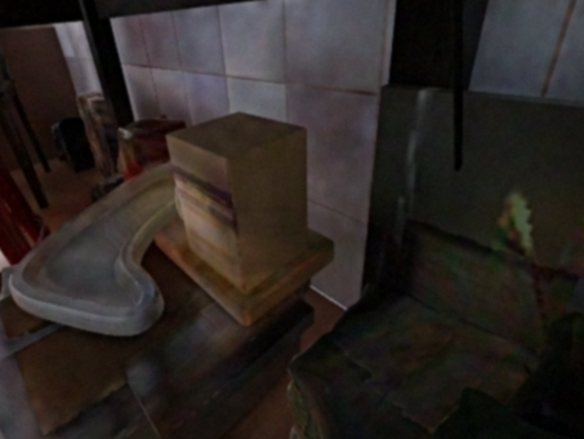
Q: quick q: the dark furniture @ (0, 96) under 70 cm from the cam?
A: No.
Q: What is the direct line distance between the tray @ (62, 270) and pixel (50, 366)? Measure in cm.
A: Roughly 16.1 cm in a straight line.
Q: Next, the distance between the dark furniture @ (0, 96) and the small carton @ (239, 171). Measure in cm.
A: About 122.6 cm apart.
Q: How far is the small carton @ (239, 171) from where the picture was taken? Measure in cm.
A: About 34.8 cm.
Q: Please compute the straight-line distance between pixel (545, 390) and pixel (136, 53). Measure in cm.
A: Roughly 123.7 cm.
